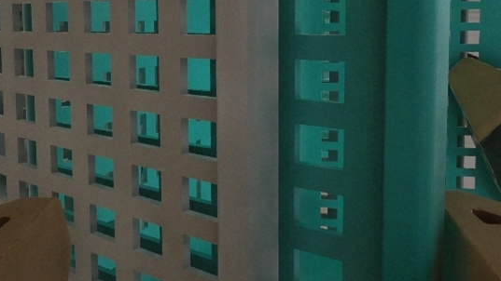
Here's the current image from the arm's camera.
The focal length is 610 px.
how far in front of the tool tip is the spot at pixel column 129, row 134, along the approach 19 mm.
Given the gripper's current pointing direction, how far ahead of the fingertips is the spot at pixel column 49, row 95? 37 mm.
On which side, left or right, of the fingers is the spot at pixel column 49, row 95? Left.
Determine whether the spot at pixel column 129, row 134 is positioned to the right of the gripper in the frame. No.
